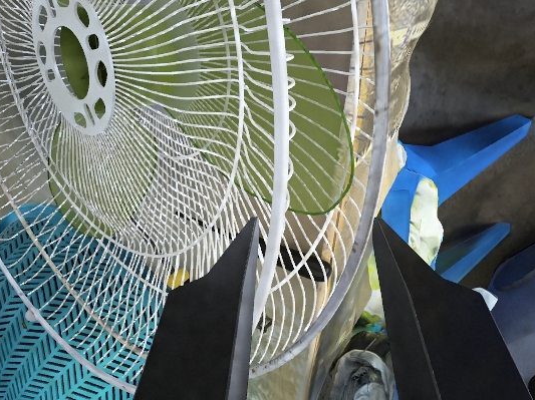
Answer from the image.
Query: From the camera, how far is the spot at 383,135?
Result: 16.5cm
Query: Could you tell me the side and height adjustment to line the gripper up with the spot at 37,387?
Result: Left by 24.1cm, down by 31.1cm
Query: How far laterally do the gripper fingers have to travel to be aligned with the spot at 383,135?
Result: Right by 2.6cm
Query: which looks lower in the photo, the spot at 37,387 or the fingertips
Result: The spot at 37,387
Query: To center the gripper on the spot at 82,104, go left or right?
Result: Left
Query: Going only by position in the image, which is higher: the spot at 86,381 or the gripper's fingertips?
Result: The gripper's fingertips
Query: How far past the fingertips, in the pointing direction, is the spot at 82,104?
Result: 20.1cm
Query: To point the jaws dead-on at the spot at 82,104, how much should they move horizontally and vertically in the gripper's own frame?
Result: Left by 14.2cm, down by 4.4cm
